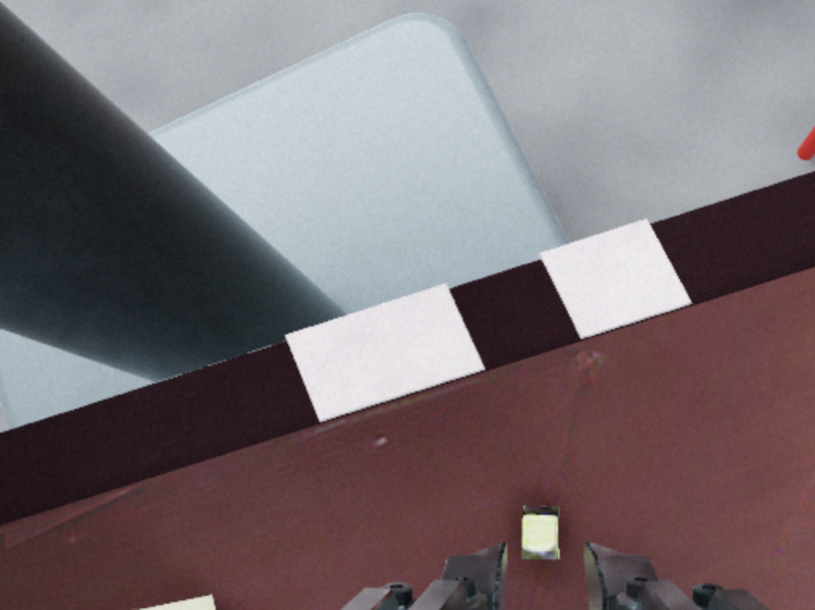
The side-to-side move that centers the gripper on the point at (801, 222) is 87 millimetres right.
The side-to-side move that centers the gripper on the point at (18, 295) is 234 millimetres left.
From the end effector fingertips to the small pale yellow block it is 19 millimetres.
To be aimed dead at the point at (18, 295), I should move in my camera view up.
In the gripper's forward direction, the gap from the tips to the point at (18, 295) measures 140 millimetres.
